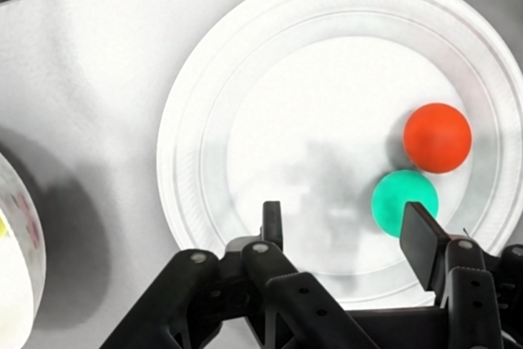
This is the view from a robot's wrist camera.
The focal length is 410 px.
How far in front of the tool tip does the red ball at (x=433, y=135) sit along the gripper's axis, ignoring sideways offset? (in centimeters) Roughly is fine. 4 centimeters
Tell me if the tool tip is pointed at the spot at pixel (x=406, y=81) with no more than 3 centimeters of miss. no
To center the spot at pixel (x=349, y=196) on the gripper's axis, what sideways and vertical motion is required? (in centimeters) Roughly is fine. right: 2 centimeters; down: 2 centimeters
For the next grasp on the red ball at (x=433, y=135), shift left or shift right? right
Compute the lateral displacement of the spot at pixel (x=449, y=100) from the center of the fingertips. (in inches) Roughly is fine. right: 3 inches
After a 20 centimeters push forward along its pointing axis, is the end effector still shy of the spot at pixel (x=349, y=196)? no
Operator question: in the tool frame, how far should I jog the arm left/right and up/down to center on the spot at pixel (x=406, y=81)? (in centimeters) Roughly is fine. right: 5 centimeters; up: 5 centimeters
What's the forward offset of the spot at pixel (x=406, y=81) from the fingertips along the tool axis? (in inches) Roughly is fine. 3 inches
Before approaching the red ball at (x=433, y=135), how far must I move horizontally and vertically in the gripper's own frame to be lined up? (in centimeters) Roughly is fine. right: 5 centimeters; up: 3 centimeters
